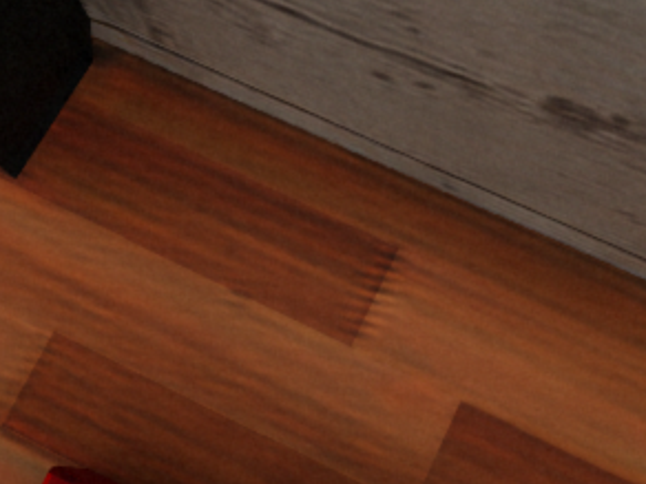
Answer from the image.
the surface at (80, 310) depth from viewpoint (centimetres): 25
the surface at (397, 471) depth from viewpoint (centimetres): 24
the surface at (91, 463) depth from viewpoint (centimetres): 24
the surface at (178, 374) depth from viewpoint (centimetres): 25
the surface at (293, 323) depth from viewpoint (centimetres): 25
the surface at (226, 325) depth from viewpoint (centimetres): 25
